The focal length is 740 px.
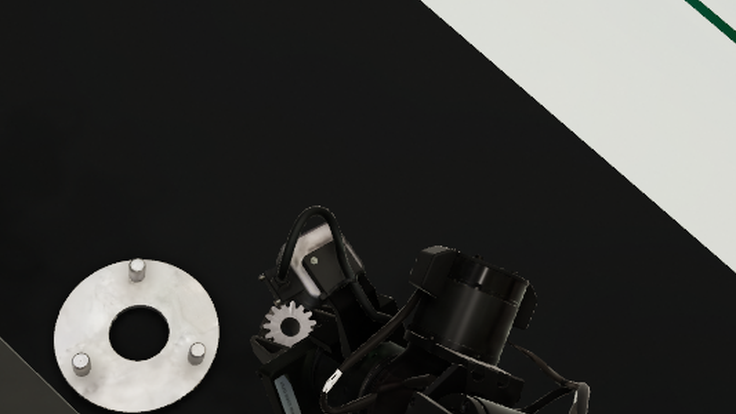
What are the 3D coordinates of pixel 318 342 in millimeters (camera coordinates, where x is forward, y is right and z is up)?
(491, -33, -90)

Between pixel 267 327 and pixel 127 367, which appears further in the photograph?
pixel 127 367

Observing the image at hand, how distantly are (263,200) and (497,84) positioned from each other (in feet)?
1.118

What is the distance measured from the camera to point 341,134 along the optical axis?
808mm

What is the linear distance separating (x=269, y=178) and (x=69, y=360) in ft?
0.840

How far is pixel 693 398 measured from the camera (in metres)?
0.790

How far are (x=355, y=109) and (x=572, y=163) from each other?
27.2cm

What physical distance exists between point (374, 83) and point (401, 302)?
10.41 inches

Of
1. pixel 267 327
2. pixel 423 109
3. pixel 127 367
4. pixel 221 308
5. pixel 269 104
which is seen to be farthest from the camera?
pixel 423 109

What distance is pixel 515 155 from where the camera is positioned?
0.864 m

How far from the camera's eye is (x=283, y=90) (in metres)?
0.812

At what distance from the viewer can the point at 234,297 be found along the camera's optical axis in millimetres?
695

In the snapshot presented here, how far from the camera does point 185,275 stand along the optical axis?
68.3 centimetres

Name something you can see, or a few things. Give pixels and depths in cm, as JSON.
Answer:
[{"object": "round plate", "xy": [105, 286], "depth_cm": 65.9}]

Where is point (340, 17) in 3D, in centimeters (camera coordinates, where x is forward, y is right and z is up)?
(87.9, -3.3, 22.6)

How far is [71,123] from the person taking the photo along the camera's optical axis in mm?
725

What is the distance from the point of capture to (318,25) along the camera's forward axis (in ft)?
2.836

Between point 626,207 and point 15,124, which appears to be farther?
point 626,207
